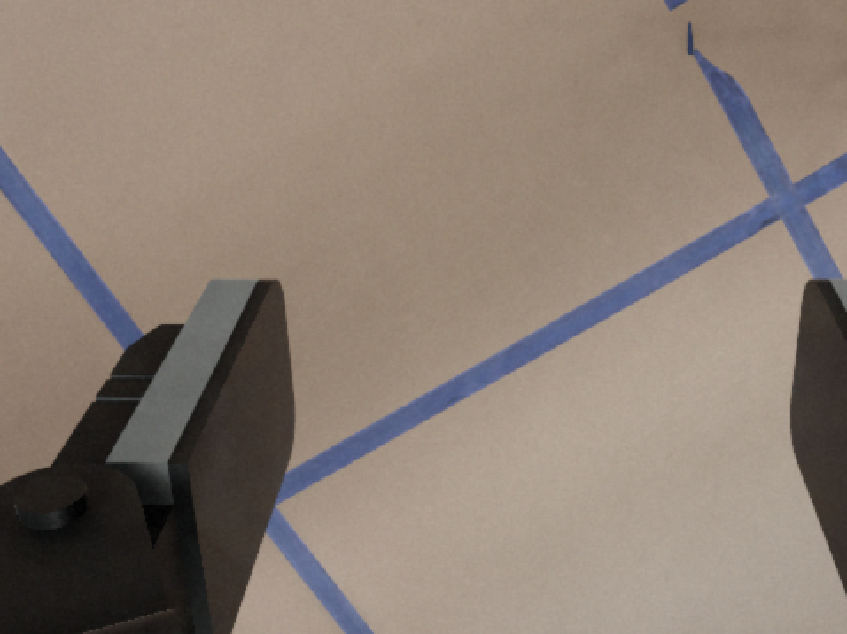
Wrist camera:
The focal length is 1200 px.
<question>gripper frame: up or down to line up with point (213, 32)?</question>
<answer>down</answer>
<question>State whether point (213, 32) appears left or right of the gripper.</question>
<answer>left</answer>
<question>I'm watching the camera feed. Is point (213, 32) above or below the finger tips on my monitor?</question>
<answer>above</answer>
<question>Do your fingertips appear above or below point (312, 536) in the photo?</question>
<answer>above</answer>
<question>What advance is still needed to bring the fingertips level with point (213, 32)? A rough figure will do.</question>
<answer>roughly 0.30 meters</answer>
